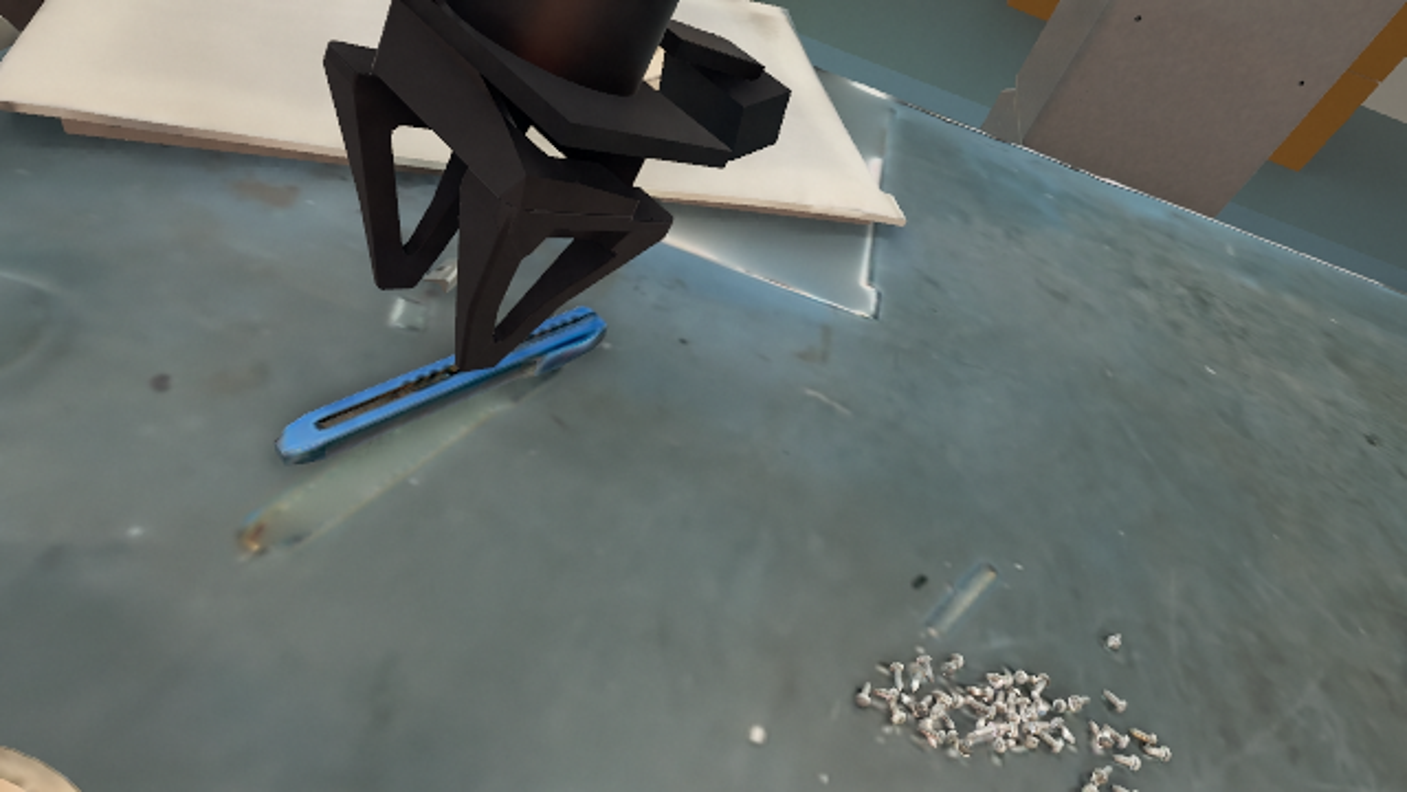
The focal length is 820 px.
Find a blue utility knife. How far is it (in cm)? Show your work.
Location: (337, 421)
Opposite edges: (274, 452), (604, 322)
Apparent span = sqrt((604 - 274)**2 + (452 - 322)**2) = 355 px
Physical span ~ 12.6 cm
Distance from the camera = focal length * physical span / apparent span = 820 * 12.6 / 355 = 29.1 cm
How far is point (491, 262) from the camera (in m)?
0.21
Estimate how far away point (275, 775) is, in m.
0.20
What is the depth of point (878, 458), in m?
0.33
